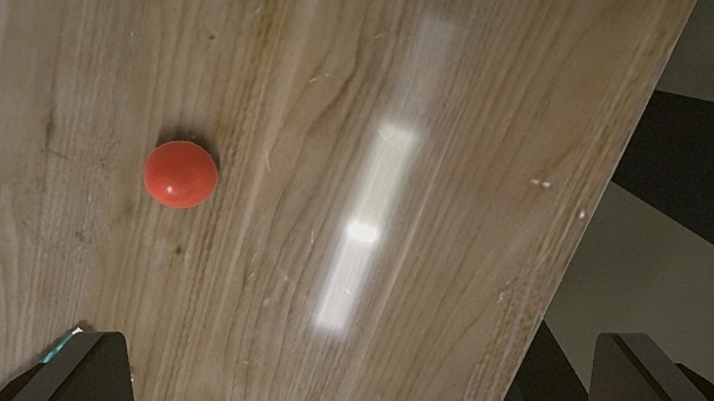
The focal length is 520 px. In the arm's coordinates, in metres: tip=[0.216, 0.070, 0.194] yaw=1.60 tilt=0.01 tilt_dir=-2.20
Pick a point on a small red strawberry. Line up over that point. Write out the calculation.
Small red strawberry: pixel (174, 186)
Going straight down, the gripper lands at: (366, 130)
Offset right in the picture ≈ -0.107 m
Offset up in the picture ≈ -0.023 m
Picture right, in the arm's axes = (cos(yaw), sin(yaw)) = (cos(1.60), sin(1.60)) = (-0.029, 1.000)
Picture up, in the arm's axes = (-sin(yaw), cos(yaw)) = (-1.000, -0.029)
Move = offset right * picture right + offset up * picture up = -0.107 * (-0.029, 1.000) + (-0.023) * (-1.000, -0.029) = (0.026, -0.106) m
Target = tip + move = (0.216, 0.070) + (0.026, -0.106) = (0.242, -0.036) m
Distance to move = sqrt(0.026^2 + (-0.106)^2) = 0.109 m
Lined up before moving (within 0.02 m)? 0.109 >= 0.02, so no
